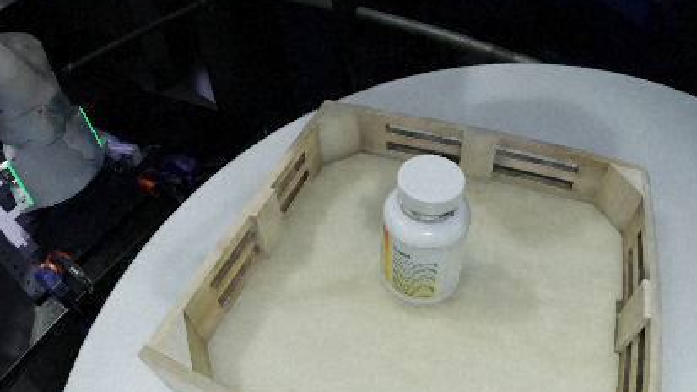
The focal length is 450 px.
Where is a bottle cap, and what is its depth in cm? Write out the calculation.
Pixel: (419, 190)
Opposite edges: (397, 185), (465, 185)
Span in pixels = 465 - 397 = 68 px
Physical span ≈ 4.0 cm
Depth = focal length * physical span / span in pixels = 450 * 4.0 / 68 = 26.5 cm
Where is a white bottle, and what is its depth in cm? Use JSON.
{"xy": [432, 255], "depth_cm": 26.9}
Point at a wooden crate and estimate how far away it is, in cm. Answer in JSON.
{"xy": [549, 367], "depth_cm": 26.4}
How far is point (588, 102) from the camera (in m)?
0.477
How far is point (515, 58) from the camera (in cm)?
88.5
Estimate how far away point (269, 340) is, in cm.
30.6
